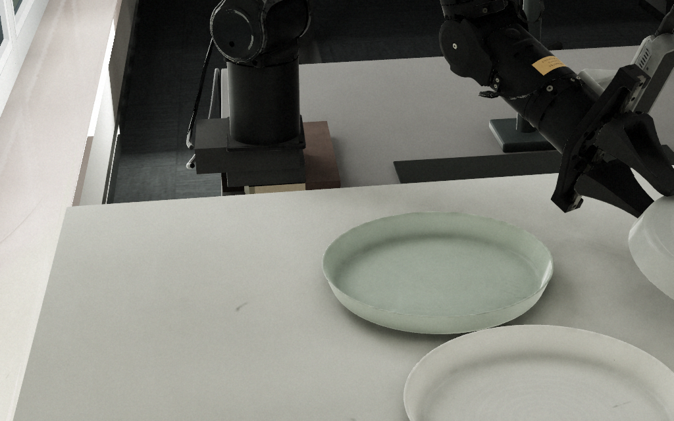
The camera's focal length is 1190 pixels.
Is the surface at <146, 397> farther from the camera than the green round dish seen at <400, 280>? nope
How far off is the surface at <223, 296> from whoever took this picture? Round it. Depth: 38 in.
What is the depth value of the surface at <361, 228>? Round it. I'd say 40 in.
